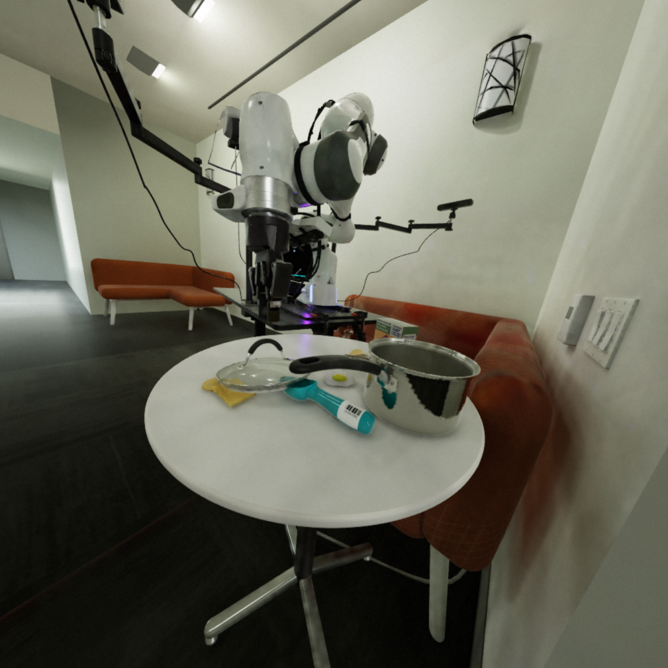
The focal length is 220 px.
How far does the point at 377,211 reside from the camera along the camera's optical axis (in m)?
1.903

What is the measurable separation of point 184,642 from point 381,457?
81.3cm

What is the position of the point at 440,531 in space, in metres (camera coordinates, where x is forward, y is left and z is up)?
(0.500, -0.240, -0.441)

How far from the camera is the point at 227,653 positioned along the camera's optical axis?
559mm

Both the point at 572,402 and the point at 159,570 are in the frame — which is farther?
the point at 159,570

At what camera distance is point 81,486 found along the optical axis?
91.3cm

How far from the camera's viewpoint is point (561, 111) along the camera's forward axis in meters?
1.181

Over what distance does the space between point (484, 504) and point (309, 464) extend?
15.94 inches

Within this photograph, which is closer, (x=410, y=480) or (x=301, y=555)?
(x=410, y=480)

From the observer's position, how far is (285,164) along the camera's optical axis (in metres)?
0.359

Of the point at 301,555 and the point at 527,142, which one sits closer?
the point at 301,555

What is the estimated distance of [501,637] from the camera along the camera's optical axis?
1.475 feet

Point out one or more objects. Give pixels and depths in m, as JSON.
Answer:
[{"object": "glass pot lid", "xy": [245, 379], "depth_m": 0.356}, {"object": "teal utensil", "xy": [364, 419], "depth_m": 0.303}, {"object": "metal pot", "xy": [411, 386], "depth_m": 0.309}]

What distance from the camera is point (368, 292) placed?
2.063 m

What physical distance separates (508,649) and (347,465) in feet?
1.732

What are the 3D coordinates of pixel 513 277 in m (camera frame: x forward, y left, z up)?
(1.401, -1.140, 0.356)

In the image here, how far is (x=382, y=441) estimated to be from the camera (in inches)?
11.97

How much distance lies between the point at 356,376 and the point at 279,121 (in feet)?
1.528
